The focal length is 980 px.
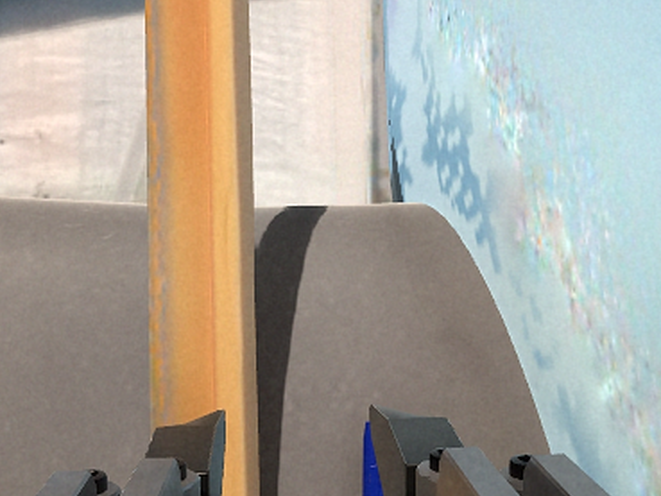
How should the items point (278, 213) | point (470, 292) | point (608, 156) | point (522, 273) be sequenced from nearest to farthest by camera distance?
1. point (608, 156)
2. point (522, 273)
3. point (470, 292)
4. point (278, 213)

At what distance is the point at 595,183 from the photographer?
0.283 m

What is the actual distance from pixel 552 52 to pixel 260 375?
0.500ft

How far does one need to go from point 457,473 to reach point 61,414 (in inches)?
9.50

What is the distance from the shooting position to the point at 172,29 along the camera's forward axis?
287 millimetres

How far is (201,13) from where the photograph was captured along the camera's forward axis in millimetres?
285

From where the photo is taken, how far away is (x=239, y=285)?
306 millimetres

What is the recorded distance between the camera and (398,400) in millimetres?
347

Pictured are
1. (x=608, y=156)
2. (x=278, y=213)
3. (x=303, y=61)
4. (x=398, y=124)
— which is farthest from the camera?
(x=303, y=61)

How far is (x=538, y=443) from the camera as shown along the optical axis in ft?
1.103

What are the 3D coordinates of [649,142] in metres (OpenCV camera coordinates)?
(0.083, -0.028, 0.258)

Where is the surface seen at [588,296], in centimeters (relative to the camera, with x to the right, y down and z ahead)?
(7.6, 1.4, 29.2)

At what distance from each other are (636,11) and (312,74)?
0.482 meters

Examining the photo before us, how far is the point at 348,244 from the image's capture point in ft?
1.315

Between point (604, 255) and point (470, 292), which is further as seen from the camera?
point (470, 292)

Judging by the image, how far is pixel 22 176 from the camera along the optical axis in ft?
2.404

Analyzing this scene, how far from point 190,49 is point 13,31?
0.521 m

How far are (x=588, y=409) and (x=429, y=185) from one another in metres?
0.160

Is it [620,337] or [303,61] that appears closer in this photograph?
[620,337]

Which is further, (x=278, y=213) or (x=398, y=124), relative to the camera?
(x=398, y=124)

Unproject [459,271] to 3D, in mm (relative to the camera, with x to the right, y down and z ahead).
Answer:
(50, 9, 381)

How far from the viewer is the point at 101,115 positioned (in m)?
0.736

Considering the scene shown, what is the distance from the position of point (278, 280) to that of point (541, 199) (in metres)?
0.116
